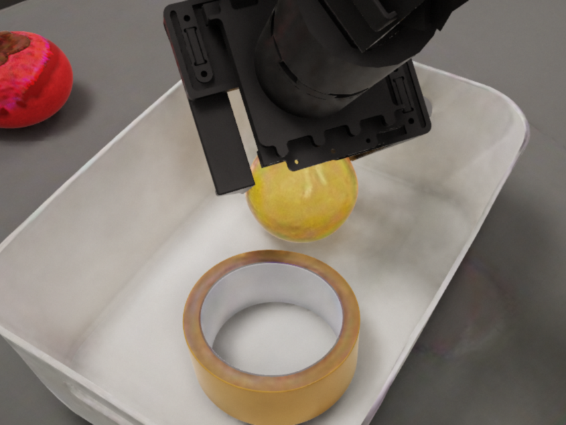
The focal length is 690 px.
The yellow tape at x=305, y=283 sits 40.9 cm from the camera.
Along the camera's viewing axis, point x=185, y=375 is 40.6 cm out.
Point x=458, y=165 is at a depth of 46.7 cm.
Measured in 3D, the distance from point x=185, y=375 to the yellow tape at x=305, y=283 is 8.8 cm.
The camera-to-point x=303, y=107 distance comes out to 33.0 cm.
